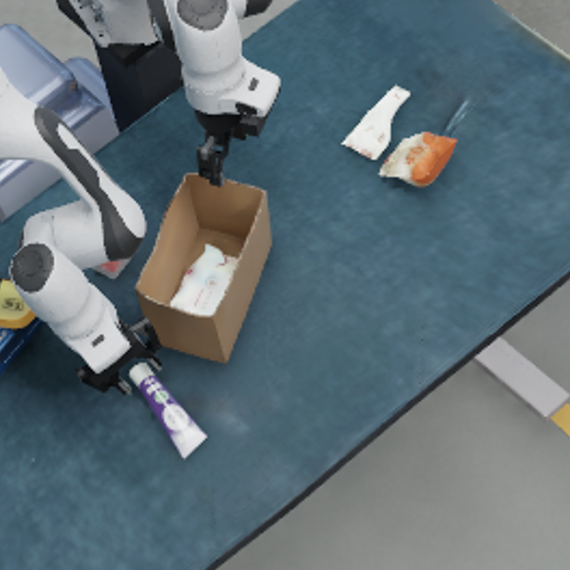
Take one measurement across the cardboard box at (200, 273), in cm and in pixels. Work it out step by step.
True size ≈ 27.7 cm
Opposite edges: (172, 348), (235, 181)
Size in pixels = √((235 − 172)² + (348 − 181)²) = 178 px
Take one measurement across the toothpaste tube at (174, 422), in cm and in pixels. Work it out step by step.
True size ≈ 13.3 cm
Opposite edges: (140, 382), (195, 446)
Size in pixels = √((195 − 140)² + (446 − 382)²) = 84 px
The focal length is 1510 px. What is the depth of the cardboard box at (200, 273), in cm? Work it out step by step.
Distance from the camera = focal length × true size ÷ size in pixels = 1510 × 27.7 ÷ 178 = 235.0 cm
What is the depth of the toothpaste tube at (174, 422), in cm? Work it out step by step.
Distance from the camera = focal length × true size ÷ size in pixels = 1510 × 13.3 ÷ 84 = 239.1 cm
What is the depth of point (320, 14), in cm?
265.9
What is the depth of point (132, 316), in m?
2.423
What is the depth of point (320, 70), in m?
2.597
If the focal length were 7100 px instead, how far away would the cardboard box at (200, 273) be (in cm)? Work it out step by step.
Distance from the camera = focal length × true size ÷ size in pixels = 7100 × 27.7 ÷ 178 = 1104.9 cm
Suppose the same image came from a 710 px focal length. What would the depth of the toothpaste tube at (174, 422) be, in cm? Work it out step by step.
Distance from the camera = focal length × true size ÷ size in pixels = 710 × 13.3 ÷ 84 = 112.4 cm
